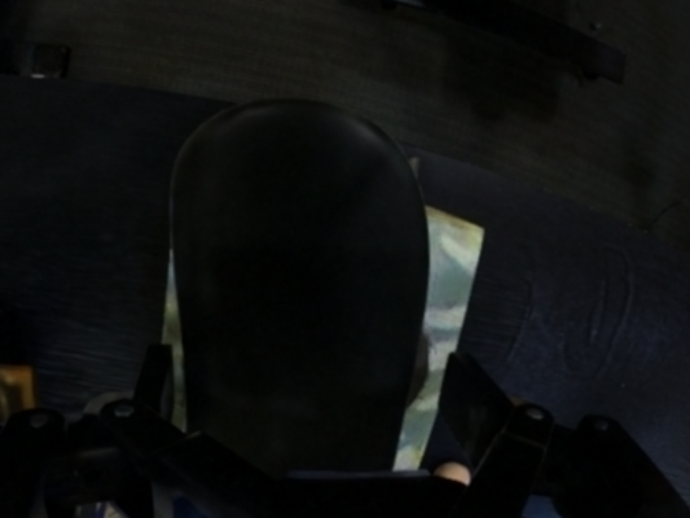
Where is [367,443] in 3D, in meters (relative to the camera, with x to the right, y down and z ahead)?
(0.008, 0.055, 0.150)

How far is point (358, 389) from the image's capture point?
0.473 ft

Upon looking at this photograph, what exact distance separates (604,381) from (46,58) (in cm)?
99.2

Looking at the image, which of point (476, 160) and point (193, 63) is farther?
point (476, 160)

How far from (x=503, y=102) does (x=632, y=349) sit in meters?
0.809

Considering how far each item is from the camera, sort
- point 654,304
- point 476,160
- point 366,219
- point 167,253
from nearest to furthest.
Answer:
point 366,219, point 167,253, point 654,304, point 476,160

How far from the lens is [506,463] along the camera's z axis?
94 millimetres

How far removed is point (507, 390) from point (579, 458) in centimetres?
26.5

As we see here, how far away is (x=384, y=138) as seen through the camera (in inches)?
5.14

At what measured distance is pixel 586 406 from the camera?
39.8cm

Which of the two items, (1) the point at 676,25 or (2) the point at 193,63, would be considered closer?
(2) the point at 193,63

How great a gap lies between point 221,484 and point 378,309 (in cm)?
7.3

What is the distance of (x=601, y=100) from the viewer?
1.139 metres

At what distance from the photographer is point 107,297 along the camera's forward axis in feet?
0.945

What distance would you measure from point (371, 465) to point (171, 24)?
959 mm

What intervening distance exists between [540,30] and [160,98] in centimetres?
93.9

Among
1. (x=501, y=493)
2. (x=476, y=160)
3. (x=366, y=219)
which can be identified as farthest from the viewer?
(x=476, y=160)

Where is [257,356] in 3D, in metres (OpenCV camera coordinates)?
(-0.023, 0.026, 0.136)

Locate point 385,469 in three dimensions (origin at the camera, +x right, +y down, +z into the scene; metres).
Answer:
(0.015, 0.066, 0.156)

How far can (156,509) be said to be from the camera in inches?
3.45

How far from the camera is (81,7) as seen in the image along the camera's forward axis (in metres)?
0.839

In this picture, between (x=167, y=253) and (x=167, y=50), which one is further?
(x=167, y=50)

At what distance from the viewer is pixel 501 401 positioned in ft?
0.440
